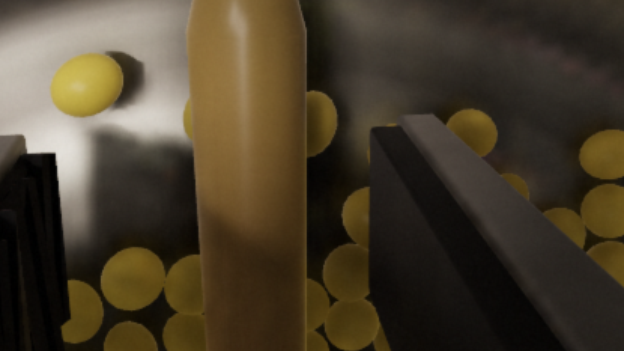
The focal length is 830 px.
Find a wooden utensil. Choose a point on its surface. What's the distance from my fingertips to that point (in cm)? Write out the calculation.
Where the fingertips would meet: at (216, 219), depth ~ 8.7 cm
Wooden utensil: at (259, 250), depth ~ 8.4 cm
Ahead = object depth - fingertip depth = 8.4 - 8.7 = -0.3 cm
Right of the fingertips ~ 0.4 cm
Down from the fingertips ~ 0.3 cm
Straight-line distance = sqrt(ahead**2 + right**2 + down**2) = sqrt((-0.3)**2 + 0.4**2 + 0.3**2) = 0.6 cm
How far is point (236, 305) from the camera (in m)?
0.086
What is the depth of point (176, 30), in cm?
9.8
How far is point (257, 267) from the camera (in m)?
0.085
